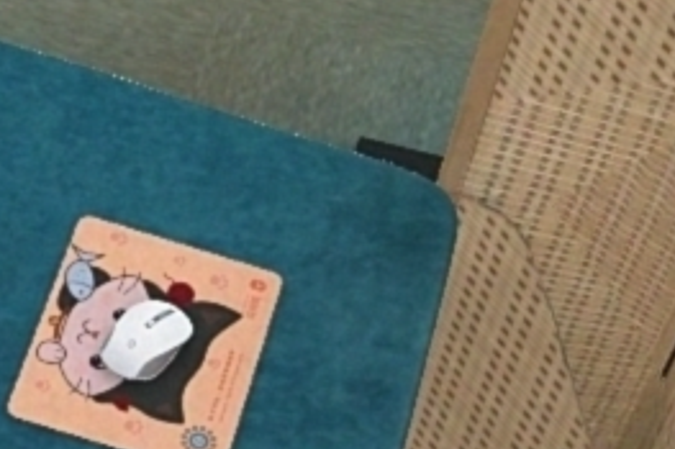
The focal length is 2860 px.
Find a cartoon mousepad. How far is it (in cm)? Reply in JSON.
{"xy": [168, 409], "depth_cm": 261.8}
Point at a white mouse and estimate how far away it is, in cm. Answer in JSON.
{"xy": [137, 347], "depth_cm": 262.2}
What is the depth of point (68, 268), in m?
2.709
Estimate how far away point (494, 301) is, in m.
3.035
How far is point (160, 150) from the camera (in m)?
2.817
